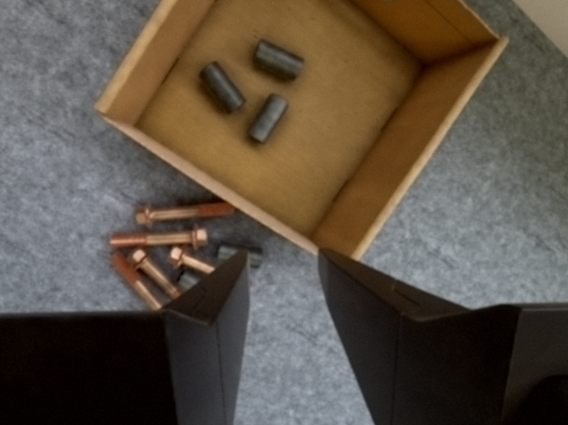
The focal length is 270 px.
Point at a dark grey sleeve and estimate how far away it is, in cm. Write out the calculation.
Location: (265, 117)
Opposite edges: (254, 140), (281, 96)
Apparent size = √((281 − 254)² + (140 − 96)²) = 52 px
True size ≈ 3.9 cm
Distance = focal length × true size ÷ apparent size = 270 × 3.9 ÷ 52 = 20.2 cm
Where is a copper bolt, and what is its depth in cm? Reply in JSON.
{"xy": [149, 213], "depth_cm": 20.5}
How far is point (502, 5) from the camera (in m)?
0.24
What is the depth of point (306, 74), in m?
0.22
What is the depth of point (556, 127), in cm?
26.0
